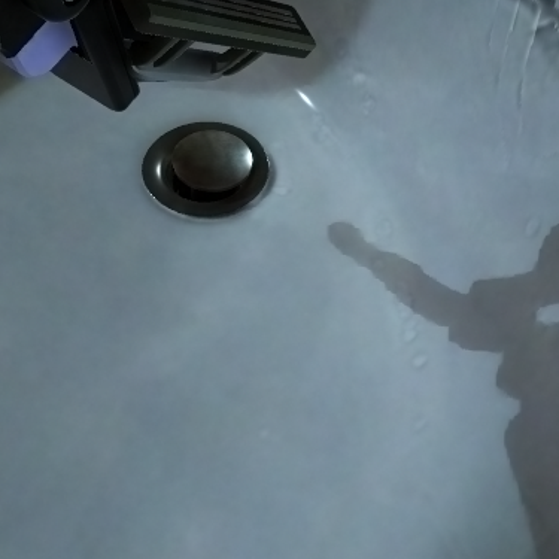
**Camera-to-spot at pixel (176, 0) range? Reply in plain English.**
The spot at pixel (176, 0) lies at roughly 8.8cm from the camera.

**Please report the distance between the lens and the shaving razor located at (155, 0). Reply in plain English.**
The distance between the camera and the shaving razor located at (155, 0) comes out to 8.4cm.

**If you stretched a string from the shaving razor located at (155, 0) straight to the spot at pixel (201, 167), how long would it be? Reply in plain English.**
The real-world distance between the shaving razor located at (155, 0) and the spot at pixel (201, 167) is approximately 17.1cm.

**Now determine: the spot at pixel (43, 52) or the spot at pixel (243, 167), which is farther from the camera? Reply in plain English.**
Of the pair the spot at pixel (43, 52) and the spot at pixel (243, 167), the one farther out is the spot at pixel (243, 167).

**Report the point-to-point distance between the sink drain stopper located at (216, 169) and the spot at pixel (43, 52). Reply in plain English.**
From the sink drain stopper located at (216, 169) to the spot at pixel (43, 52) it is 16.7cm.

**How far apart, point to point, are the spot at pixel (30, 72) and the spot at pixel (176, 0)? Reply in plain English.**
Straight-line distance, the spot at pixel (30, 72) to the spot at pixel (176, 0): 2.6cm.

